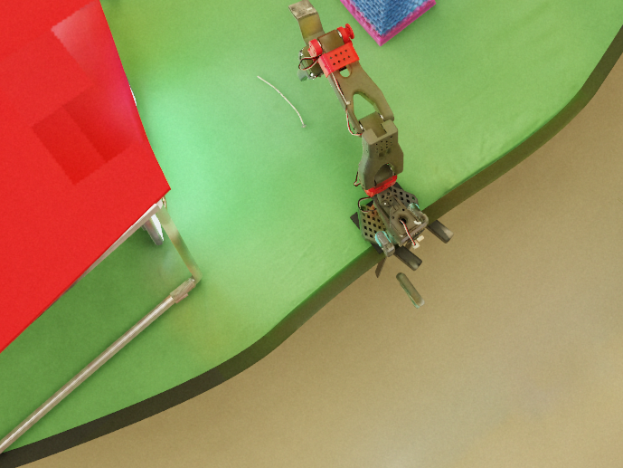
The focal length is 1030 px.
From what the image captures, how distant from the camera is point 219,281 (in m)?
1.680

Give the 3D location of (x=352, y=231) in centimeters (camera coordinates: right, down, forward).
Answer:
(6.7, -0.5, 169.0)

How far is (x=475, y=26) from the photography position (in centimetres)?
178.7

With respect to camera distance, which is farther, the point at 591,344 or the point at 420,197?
the point at 591,344

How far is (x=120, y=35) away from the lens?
177.5 centimetres

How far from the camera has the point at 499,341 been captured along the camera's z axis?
2.411 meters

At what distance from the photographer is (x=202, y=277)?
1682mm

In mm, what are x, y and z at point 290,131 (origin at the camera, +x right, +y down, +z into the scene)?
(-35, -173, 1741)

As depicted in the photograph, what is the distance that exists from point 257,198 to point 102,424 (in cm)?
43.4

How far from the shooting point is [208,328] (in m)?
1.665

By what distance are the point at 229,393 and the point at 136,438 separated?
9.06 inches

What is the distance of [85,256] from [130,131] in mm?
162

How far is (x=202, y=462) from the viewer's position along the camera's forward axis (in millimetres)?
2345

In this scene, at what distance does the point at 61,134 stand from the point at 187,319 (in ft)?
1.614

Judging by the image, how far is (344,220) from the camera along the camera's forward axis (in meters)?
1.695

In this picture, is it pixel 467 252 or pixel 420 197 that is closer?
pixel 420 197

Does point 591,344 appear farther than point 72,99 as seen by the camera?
Yes
